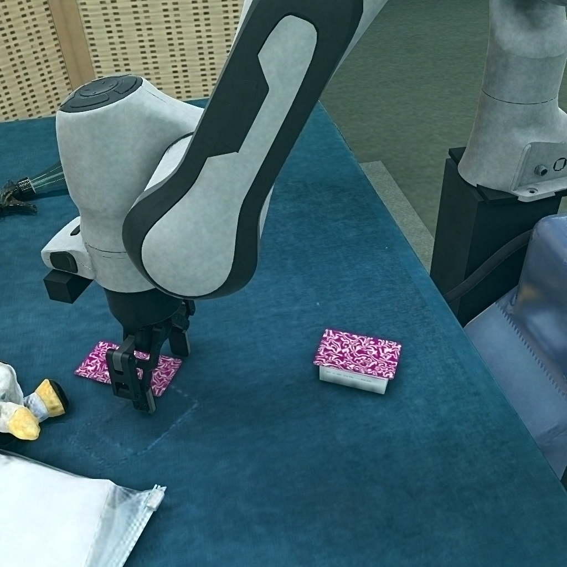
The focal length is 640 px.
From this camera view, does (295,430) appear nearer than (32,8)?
Yes

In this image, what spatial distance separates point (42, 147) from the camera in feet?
3.863

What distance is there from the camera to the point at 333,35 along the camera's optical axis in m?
0.371

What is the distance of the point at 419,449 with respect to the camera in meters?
0.637

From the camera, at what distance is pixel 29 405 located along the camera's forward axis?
0.662 meters

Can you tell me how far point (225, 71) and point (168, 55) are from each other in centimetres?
141.4

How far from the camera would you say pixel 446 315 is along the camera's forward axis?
786mm

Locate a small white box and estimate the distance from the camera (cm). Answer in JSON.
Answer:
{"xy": [325, 374], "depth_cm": 70.2}

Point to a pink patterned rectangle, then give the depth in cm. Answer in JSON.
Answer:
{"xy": [89, 371], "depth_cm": 73.3}

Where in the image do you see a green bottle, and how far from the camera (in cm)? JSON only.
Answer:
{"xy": [51, 179], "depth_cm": 103.1}

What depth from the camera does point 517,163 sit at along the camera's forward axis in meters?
0.954

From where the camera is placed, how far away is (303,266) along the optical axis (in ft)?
2.862

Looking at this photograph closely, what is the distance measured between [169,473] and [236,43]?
42.0 centimetres

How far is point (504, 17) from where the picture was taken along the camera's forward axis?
2.913 ft

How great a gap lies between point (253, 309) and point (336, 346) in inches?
5.52

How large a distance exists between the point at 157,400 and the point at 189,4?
1243 millimetres

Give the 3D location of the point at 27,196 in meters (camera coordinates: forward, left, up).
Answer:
(1.042, 0.417, 0.141)

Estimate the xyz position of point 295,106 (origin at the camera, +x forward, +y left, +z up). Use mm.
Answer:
(391, -8, 109)

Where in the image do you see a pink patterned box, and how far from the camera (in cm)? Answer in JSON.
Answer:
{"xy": [340, 343], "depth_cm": 71.9}

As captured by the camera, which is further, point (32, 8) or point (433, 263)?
point (32, 8)

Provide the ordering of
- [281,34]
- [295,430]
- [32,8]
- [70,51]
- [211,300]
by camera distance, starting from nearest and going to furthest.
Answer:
[281,34] < [295,430] < [211,300] < [32,8] < [70,51]
